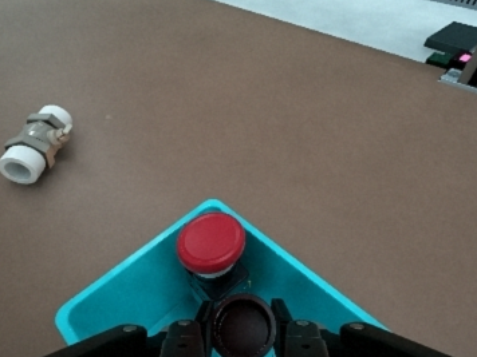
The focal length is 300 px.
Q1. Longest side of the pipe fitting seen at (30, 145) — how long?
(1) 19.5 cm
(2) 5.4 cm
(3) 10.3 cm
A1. (3) 10.3 cm

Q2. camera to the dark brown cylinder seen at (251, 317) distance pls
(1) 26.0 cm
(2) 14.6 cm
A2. (2) 14.6 cm

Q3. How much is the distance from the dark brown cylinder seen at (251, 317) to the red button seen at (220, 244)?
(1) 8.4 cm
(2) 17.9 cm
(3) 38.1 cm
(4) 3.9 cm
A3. (4) 3.9 cm

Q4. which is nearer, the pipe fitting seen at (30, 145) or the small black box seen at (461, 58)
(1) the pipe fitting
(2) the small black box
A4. (1) the pipe fitting

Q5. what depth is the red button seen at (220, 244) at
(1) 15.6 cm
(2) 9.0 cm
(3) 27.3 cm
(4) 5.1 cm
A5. (1) 15.6 cm

